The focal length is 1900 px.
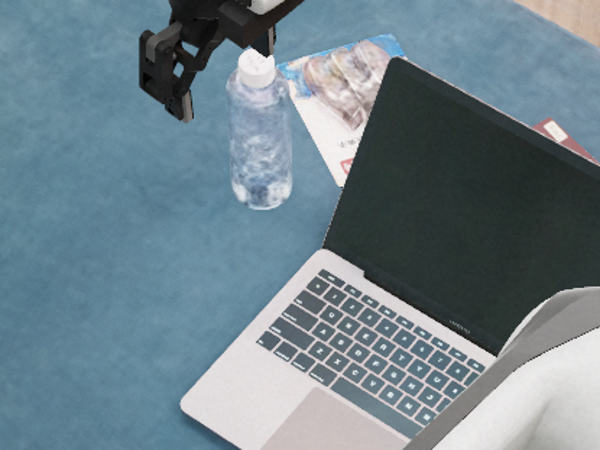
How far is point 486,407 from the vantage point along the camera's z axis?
91.3 cm

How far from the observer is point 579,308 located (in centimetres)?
96.8

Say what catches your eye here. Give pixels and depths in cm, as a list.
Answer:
- clear plastic bottle [263,180]: 174.6 cm

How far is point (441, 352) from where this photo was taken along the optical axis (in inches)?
66.01

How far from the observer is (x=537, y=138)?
1.60 meters

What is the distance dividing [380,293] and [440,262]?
0.07m

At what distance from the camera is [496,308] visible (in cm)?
166.8

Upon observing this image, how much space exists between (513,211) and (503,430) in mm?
737

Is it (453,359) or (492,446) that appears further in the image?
(453,359)

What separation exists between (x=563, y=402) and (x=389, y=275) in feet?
2.52

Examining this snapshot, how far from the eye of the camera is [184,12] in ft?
4.65

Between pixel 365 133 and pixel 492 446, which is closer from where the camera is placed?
pixel 492 446

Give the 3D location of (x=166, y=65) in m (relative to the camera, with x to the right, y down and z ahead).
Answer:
(-0.100, -0.119, 1.431)

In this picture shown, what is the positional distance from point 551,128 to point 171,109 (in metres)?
0.44

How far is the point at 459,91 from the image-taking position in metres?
1.63

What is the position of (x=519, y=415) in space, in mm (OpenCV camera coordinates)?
(107, 93, 922)

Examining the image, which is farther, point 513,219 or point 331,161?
point 331,161

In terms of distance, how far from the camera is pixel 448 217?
1669mm
